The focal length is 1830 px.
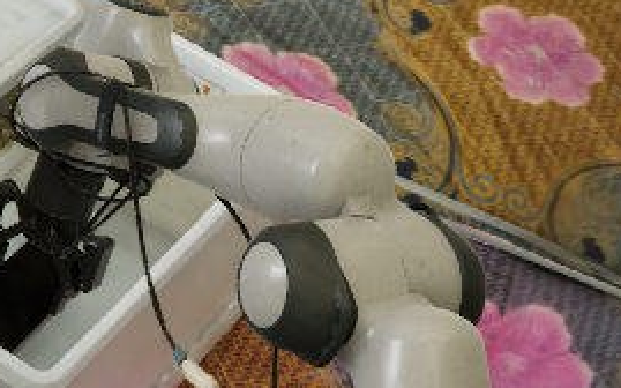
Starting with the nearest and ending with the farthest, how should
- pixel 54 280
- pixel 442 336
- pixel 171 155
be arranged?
pixel 442 336 → pixel 171 155 → pixel 54 280

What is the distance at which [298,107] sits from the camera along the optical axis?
61.46 inches

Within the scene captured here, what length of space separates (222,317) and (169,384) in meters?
0.110

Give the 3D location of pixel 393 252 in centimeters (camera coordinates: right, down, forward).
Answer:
(6.7, 4.7, 147.1)

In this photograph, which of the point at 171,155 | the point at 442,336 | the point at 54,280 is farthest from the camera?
the point at 54,280

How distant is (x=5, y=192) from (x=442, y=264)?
24.26 inches

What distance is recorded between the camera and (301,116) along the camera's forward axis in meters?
1.544

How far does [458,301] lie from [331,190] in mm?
138

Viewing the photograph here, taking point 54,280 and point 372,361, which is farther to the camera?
point 54,280

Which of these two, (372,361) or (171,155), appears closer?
(372,361)

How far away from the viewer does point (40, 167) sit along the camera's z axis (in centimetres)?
189.2

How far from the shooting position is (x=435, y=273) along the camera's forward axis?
1.490m

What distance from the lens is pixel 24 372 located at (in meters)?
1.685

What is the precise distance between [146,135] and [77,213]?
30.5 cm

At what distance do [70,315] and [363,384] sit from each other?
76.5 cm

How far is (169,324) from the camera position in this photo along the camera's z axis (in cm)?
194.9

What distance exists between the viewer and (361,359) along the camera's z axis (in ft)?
4.703

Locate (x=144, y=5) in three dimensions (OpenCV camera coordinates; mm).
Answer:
(-166, -188, 1829)

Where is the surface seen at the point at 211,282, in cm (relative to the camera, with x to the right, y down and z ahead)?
(-10.9, 9.7, 201.2)

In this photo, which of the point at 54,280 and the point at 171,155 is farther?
the point at 54,280

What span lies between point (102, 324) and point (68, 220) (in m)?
0.205

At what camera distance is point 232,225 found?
1966mm

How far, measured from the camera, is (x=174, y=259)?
1.828m
